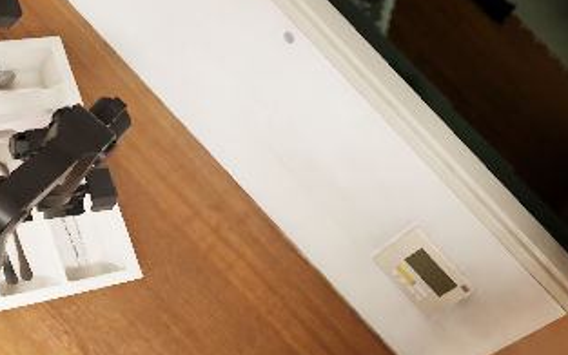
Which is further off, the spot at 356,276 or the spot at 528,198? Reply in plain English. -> Farther: the spot at 356,276
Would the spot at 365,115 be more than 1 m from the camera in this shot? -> yes
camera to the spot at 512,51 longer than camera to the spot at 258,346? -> no
